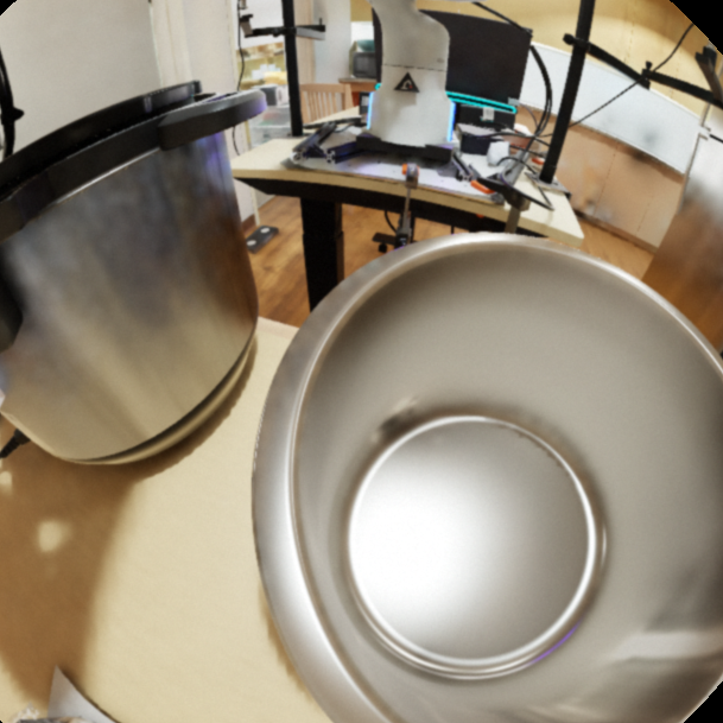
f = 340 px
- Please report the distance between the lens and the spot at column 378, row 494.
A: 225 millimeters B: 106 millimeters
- A
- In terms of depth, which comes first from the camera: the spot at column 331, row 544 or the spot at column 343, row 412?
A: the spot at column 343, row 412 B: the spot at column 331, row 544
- A
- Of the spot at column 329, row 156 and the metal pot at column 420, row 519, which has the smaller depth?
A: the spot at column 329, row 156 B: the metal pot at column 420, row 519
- B
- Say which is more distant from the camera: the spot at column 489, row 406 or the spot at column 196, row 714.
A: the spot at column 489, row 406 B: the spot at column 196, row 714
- A
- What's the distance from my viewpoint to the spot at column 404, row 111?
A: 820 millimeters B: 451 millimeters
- B
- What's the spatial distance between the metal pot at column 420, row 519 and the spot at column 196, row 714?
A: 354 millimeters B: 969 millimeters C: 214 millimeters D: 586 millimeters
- C
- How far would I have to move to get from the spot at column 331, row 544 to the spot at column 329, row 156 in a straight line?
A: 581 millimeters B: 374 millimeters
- A
